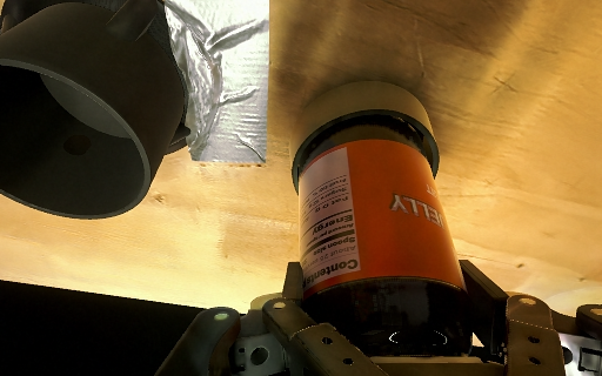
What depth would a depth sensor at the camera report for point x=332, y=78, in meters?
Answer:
approximately 0.189 m
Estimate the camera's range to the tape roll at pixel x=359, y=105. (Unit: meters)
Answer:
approximately 0.175 m
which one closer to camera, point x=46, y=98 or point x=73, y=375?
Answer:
point x=46, y=98
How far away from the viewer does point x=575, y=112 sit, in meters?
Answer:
approximately 0.201 m
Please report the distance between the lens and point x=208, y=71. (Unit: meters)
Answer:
approximately 0.182 m
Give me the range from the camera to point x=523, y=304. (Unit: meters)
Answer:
approximately 0.113 m
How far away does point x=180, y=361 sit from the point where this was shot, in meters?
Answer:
approximately 0.091 m
